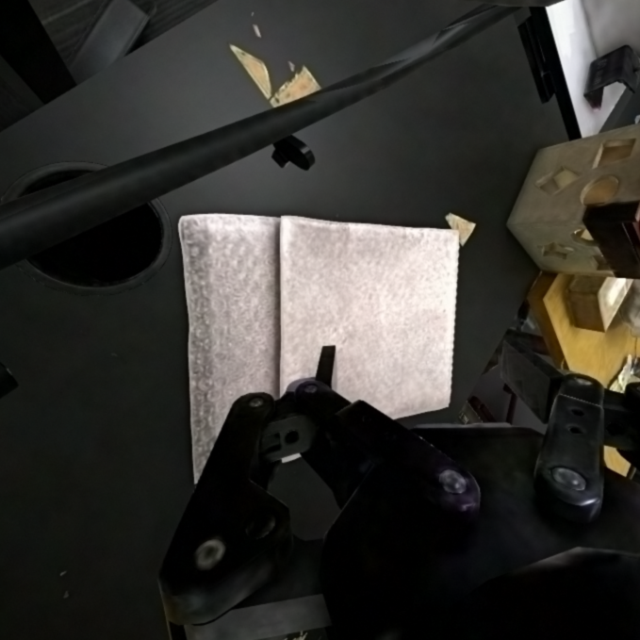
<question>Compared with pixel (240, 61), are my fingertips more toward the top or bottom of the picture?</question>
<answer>bottom</answer>
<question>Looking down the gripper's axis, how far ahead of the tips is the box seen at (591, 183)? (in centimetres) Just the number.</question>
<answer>22.5</answer>
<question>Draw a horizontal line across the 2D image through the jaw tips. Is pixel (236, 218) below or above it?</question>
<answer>above</answer>
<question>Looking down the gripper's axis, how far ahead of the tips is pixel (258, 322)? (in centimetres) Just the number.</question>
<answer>7.6</answer>
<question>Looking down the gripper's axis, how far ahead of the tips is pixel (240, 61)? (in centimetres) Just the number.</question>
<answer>9.8</answer>
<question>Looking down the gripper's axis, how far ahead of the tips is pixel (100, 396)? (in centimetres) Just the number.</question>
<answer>2.2</answer>
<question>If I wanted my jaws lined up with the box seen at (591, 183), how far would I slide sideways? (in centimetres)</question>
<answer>right 26.2</answer>
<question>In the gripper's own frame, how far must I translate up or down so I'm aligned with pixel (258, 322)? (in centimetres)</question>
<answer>down 1.2</answer>
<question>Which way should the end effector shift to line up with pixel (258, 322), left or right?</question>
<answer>left</answer>
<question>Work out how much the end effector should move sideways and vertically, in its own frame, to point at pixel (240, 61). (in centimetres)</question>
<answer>left 11.9 and up 18.9</answer>
